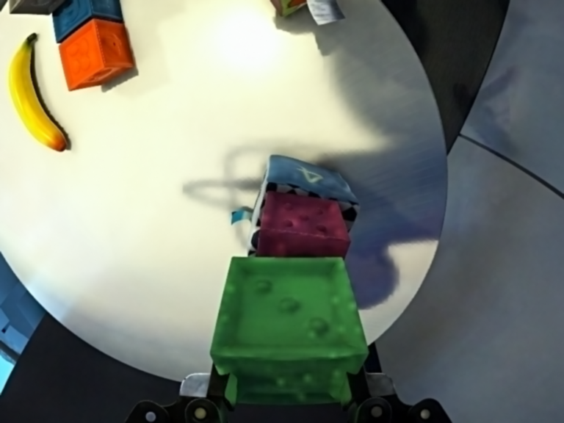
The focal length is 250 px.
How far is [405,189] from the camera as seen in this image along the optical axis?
0.888 feet

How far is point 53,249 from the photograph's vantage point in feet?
1.116

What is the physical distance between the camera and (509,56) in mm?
601

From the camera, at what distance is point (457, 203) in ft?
2.753

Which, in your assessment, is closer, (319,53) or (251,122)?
(319,53)

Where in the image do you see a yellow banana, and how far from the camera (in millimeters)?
(50, 139), 211 millimeters

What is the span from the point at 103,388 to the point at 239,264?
94.1cm

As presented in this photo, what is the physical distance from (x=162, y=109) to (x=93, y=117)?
101 mm

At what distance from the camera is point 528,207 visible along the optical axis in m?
0.510

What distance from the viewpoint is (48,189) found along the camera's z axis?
276 millimetres

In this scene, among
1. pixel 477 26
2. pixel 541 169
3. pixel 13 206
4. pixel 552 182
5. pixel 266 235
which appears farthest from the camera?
pixel 477 26

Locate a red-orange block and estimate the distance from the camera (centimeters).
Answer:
(92,66), 15.6 centimeters

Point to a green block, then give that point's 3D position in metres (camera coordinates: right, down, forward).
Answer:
(294, 320), at (0.005, 0.042, 0.090)

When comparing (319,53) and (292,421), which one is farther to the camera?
(292,421)

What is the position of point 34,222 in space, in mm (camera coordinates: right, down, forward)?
(-466, 21, 311)

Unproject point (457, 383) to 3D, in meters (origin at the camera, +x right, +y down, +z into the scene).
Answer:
(0.564, 0.552, 0.531)

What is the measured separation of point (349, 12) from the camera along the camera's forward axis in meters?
0.179

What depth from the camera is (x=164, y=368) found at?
54.8 cm

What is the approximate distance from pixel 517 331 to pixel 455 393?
284 millimetres

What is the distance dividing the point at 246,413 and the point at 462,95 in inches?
61.59
